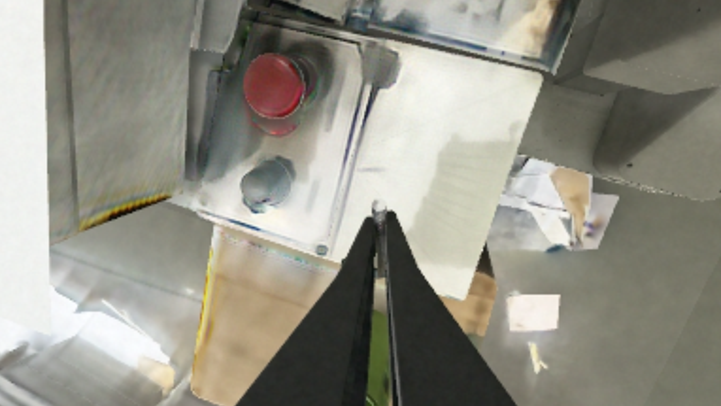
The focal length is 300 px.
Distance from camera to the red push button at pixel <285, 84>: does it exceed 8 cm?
yes
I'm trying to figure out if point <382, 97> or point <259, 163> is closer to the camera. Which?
point <382, 97>
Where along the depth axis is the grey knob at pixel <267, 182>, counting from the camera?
~19.3 cm
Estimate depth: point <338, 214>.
~20.6 cm
